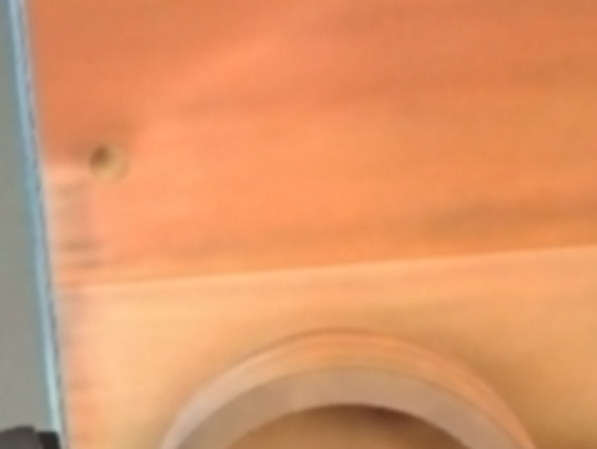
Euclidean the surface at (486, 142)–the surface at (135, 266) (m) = 0.037
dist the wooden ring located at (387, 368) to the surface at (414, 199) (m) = 0.021
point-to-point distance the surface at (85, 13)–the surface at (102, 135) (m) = 0.012
